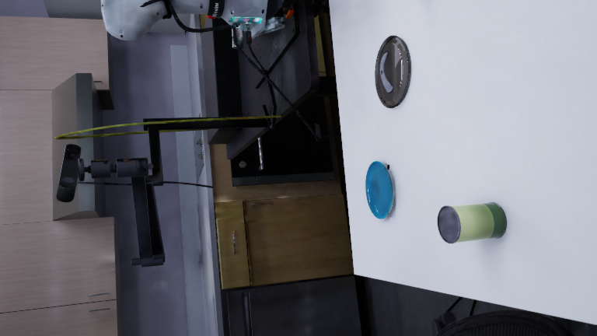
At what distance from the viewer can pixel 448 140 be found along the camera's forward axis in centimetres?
64.4

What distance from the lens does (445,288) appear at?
66.8 centimetres

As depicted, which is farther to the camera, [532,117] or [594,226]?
[532,117]

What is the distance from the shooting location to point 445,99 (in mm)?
648

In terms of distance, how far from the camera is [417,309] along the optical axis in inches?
89.10

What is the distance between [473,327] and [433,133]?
0.685 m

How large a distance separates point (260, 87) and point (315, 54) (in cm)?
46.6

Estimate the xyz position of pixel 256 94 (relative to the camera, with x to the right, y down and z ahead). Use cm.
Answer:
(-13.6, -23.7, 157.7)

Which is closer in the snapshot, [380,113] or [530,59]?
[530,59]

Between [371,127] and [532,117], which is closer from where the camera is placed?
[532,117]

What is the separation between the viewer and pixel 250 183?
2.675m

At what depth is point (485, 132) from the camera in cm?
57.3

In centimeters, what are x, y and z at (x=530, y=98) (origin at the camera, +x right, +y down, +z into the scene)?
(23.8, -7.1, 50.3)

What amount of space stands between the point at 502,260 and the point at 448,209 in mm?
88

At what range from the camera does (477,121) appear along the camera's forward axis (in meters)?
0.586

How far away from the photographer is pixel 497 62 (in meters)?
0.548

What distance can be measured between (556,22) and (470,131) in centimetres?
16.6
